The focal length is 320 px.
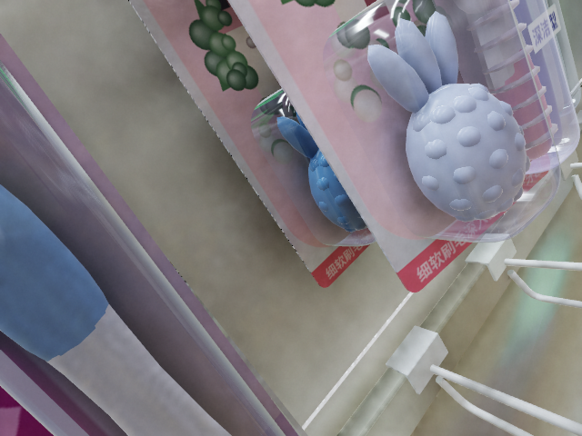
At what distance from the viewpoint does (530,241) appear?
24.2cm

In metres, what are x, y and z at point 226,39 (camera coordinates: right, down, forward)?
(-0.021, -0.059, 0.106)

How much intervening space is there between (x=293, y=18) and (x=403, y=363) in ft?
0.591

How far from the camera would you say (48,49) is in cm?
12.1

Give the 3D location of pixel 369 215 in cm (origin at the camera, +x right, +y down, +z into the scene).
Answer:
(2.0, -0.1, 8.3)

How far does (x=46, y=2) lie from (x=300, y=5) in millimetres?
111

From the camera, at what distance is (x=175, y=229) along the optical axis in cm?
14.1

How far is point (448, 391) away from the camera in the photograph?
18.6cm

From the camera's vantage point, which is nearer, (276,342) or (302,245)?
(302,245)

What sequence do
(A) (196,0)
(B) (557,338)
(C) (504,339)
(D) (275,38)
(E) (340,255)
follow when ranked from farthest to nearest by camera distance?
(B) (557,338)
(C) (504,339)
(E) (340,255)
(A) (196,0)
(D) (275,38)

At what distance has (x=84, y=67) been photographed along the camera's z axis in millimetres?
126

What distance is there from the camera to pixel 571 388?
0.316 meters

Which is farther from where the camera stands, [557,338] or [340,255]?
[557,338]

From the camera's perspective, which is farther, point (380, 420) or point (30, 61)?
point (380, 420)

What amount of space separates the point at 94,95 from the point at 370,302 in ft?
0.568

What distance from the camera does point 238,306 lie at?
0.154 m

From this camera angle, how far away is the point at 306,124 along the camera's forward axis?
0.073 m

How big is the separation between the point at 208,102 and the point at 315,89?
44mm

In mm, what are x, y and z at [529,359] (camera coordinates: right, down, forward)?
(207, 123, 280)

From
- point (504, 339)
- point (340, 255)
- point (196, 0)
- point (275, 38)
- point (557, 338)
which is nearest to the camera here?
point (275, 38)

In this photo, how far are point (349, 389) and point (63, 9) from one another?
0.734 ft

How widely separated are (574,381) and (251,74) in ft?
1.370

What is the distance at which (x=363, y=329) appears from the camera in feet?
0.627
